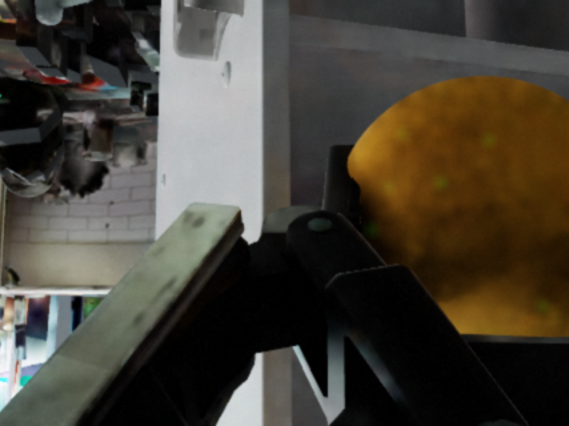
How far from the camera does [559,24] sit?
459 mm

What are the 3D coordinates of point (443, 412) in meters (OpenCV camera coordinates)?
(0.017, 0.021, 0.075)

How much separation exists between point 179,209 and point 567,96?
20.1 centimetres

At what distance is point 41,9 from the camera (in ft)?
1.34

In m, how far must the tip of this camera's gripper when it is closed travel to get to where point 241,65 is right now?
0.10

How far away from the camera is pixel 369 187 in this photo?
137 mm

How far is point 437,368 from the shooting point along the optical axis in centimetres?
8.1

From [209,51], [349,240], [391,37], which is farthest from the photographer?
[209,51]

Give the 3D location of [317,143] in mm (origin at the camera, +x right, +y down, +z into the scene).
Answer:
(16, -34, 339)

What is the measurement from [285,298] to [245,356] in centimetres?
1.4

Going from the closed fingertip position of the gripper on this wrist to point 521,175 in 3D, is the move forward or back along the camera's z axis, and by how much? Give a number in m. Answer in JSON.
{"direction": "back", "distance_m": 0.040}

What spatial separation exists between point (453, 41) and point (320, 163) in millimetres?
151

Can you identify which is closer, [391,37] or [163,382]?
[163,382]

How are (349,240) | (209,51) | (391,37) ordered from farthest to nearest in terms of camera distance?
(209,51) > (391,37) > (349,240)

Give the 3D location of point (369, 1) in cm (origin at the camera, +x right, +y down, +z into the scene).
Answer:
(6.7, -16.7, 55.1)

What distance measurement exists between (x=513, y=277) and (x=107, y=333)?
0.239ft

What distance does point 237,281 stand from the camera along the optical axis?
0.383ft

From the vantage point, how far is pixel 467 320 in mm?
129

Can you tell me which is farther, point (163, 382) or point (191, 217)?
point (191, 217)

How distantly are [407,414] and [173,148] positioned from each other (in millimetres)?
341

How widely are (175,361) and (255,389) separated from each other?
0.11 meters

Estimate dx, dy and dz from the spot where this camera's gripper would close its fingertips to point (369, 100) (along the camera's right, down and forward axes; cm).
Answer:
(-1.0, -3.5, 10.9)

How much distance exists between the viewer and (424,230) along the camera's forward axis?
127 millimetres

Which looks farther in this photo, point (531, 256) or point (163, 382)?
point (531, 256)

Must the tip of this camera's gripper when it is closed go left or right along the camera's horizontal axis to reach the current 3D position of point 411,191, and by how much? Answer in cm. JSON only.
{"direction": "left", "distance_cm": 2.0}

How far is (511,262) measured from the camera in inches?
4.89

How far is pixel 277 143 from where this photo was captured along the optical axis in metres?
0.21
